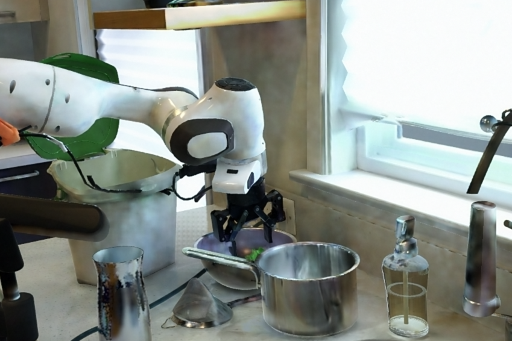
The clear soap dispenser near column 414, row 285 width, in cm?
6.2 centimeters
what is distance between the clear soap dispenser near column 414, row 285 and the steel pot near column 315, row 297
(Unit: cm)
15.1 centimeters
